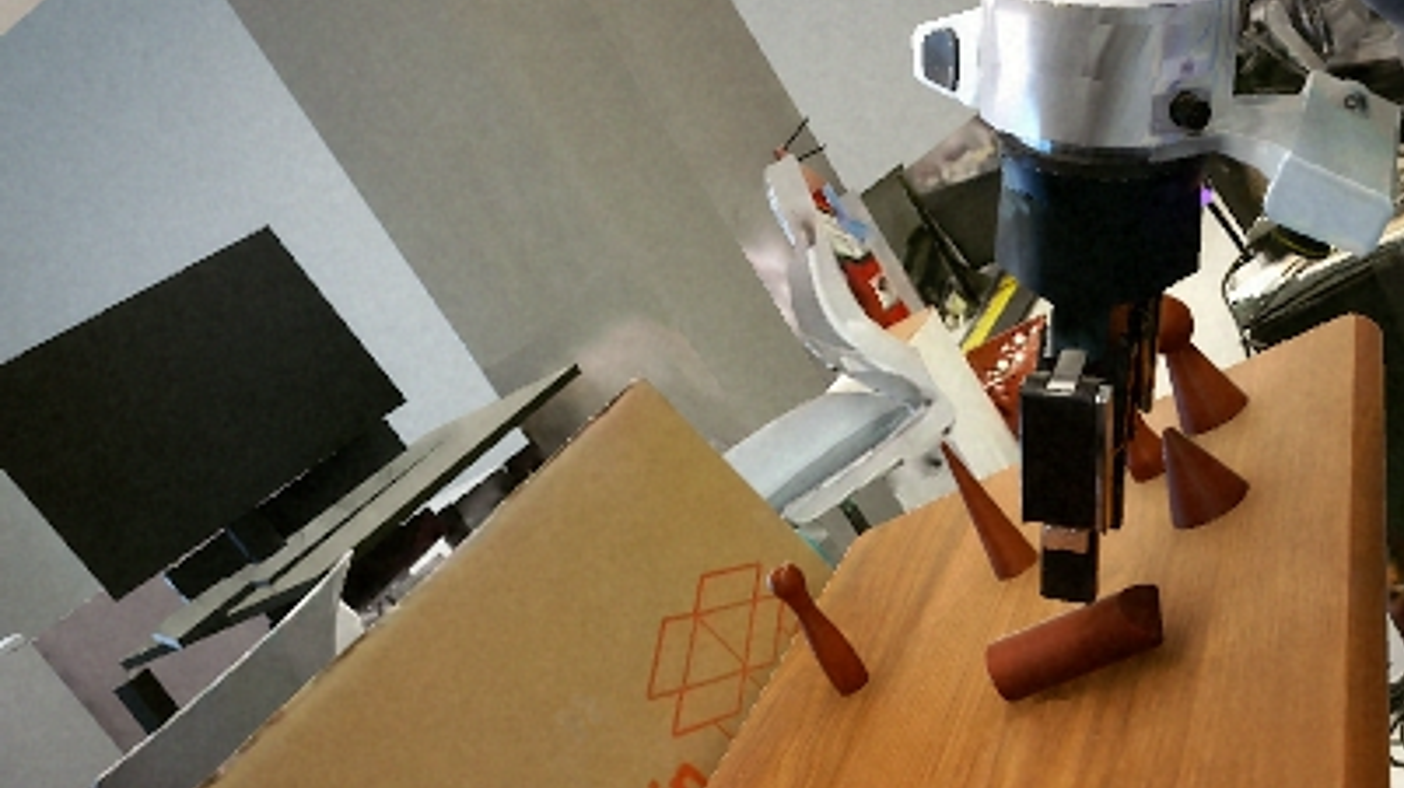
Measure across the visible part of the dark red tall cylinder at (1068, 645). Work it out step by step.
True size ≈ 7.6 cm
Endpoints: (990, 676), (1161, 610)
Apparent size = √((1161 - 990)² + (676 - 610)²) = 183 px
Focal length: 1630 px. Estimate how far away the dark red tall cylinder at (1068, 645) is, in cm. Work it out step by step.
Distance from the camera = focal length · true size / apparent size = 1630 · 7.6 / 183 = 67.7 cm
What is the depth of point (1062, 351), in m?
0.569
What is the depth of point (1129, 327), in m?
0.612
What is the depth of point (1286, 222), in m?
0.514
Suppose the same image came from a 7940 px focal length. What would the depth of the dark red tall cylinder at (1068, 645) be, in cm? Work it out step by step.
Distance from the camera = focal length · true size / apparent size = 7940 · 7.6 / 183 = 329.7 cm
